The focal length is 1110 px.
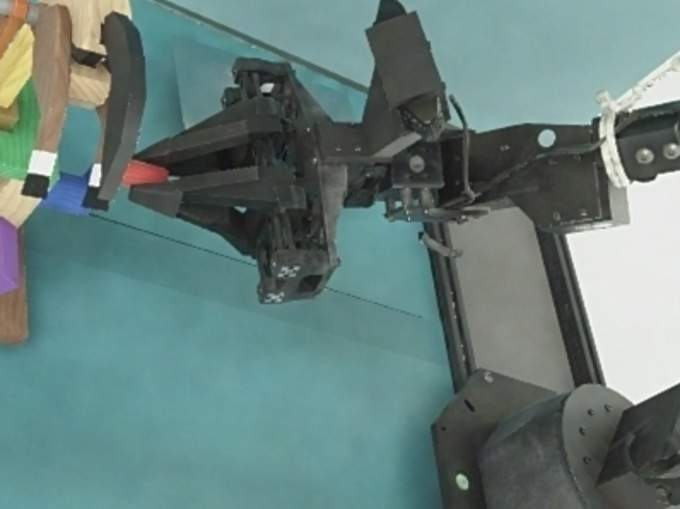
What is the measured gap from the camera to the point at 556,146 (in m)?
0.67

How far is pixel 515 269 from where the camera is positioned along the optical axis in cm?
102.6

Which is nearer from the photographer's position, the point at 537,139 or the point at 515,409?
the point at 537,139

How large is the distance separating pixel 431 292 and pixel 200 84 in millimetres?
254

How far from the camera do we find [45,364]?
2.113 ft

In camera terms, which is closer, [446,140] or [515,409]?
[446,140]

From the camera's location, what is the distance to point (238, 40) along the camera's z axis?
36.45 inches

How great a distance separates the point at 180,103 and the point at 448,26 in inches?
10.49

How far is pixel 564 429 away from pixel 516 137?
206 millimetres

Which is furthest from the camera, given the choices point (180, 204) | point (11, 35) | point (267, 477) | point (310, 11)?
point (310, 11)

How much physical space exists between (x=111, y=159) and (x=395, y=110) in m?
0.23

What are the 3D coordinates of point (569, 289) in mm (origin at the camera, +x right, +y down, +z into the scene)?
(210, 32, 1027)

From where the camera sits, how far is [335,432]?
2.514 feet

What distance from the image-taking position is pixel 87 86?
460 millimetres

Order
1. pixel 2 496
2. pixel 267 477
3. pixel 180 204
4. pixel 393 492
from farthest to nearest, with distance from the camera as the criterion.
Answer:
pixel 393 492 → pixel 267 477 → pixel 180 204 → pixel 2 496

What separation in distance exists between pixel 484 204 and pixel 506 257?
13.34 inches

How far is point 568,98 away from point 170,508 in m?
0.60

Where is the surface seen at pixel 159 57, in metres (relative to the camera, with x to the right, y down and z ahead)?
(-0.140, -0.153, 0.851)

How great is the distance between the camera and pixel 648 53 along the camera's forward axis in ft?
3.40

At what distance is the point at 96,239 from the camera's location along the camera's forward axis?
71.8 centimetres

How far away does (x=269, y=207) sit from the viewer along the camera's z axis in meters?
0.63

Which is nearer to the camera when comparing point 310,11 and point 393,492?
point 393,492

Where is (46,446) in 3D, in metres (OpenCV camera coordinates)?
(-0.166, 0.109, 0.618)
